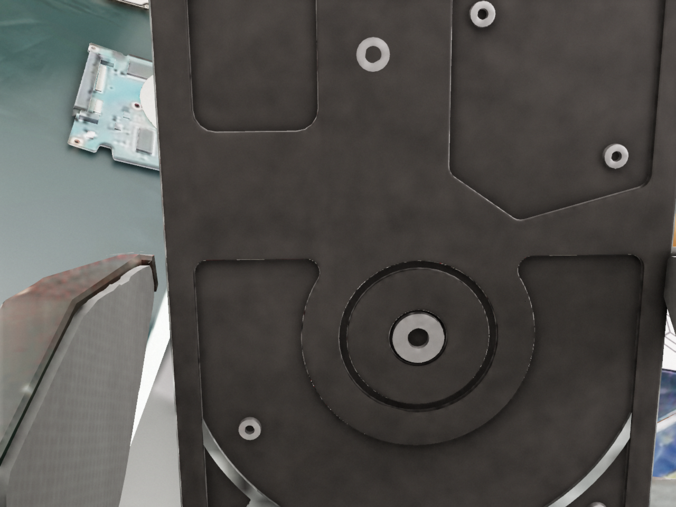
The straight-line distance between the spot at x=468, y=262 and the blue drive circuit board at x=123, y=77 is 27.8 centimeters.
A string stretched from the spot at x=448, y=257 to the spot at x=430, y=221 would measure 0.6 centimeters.
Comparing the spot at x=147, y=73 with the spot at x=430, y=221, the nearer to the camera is the spot at x=430, y=221.
